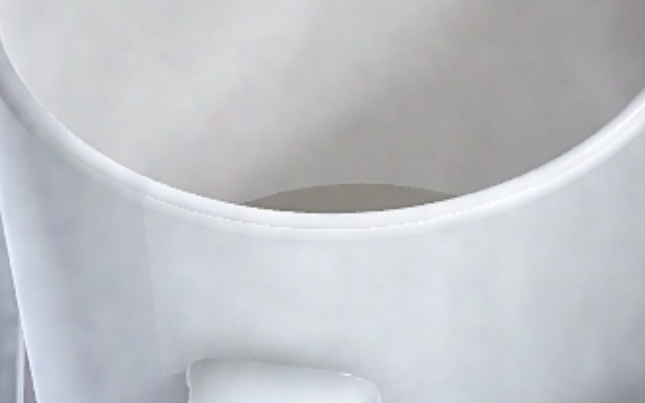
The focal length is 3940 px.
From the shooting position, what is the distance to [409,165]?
50.8 cm

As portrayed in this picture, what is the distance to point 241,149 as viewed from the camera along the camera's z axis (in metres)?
0.503

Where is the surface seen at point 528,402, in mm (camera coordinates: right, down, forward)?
(23, 22, 434)

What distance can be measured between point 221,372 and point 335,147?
89 millimetres

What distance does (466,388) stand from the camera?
427mm

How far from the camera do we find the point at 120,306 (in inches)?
16.77

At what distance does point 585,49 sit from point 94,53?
5.9 centimetres

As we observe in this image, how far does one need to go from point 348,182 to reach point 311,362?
0.092m

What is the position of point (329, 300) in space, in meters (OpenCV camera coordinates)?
(0.001, 0.010, 0.413)

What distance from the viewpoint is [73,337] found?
0.439m

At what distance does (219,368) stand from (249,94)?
0.266ft

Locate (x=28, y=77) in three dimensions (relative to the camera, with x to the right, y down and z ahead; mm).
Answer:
(-34, -14, 457)

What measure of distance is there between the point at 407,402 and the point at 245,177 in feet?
0.281

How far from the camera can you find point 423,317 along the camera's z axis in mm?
416

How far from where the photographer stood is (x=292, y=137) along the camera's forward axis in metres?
0.504

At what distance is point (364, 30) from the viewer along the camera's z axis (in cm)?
49.2

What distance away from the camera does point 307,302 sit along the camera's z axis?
1.356 ft
